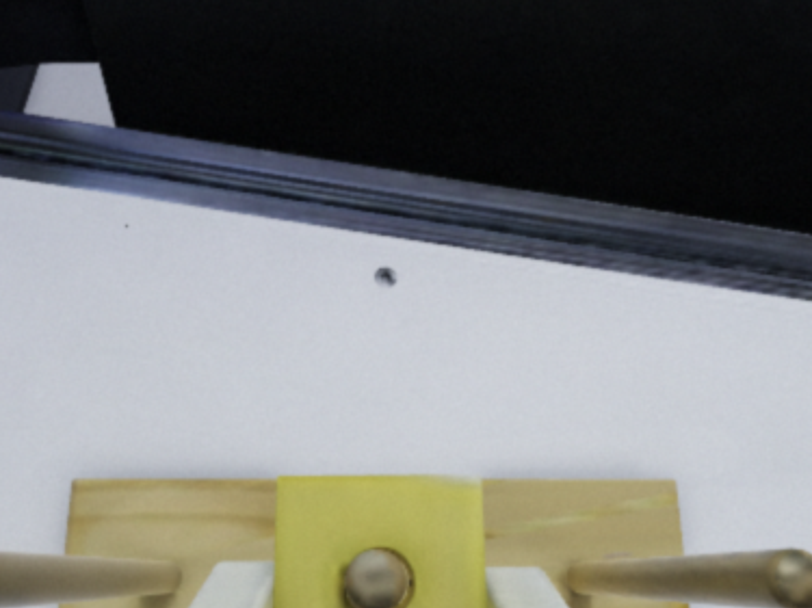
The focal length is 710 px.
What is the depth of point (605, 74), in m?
0.45
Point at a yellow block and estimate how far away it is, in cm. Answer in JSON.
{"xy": [358, 516], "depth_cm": 16.9}
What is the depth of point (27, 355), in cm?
35.8
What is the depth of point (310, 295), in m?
0.37
